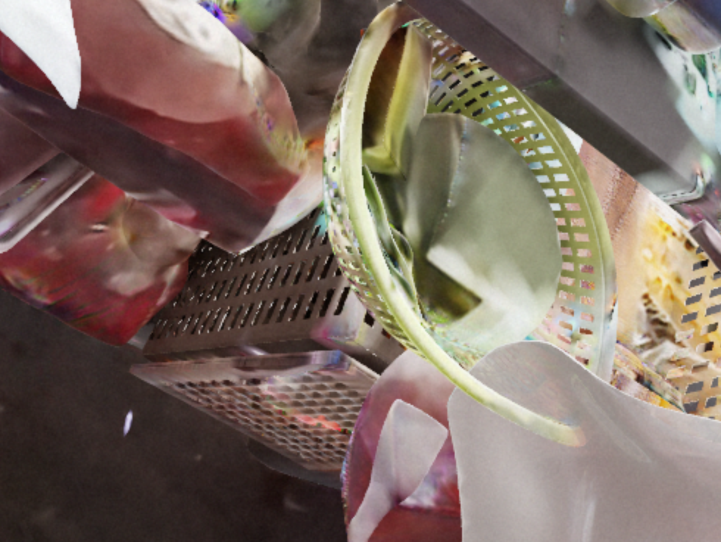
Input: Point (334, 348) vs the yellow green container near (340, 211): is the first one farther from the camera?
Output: yes
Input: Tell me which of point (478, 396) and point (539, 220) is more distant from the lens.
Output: point (539, 220)
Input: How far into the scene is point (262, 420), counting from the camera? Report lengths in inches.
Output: about 41.1 in
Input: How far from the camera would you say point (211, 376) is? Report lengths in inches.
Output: about 36.7 in
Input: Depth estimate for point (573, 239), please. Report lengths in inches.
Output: about 24.7 in
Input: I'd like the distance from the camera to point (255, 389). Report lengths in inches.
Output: about 36.3 in
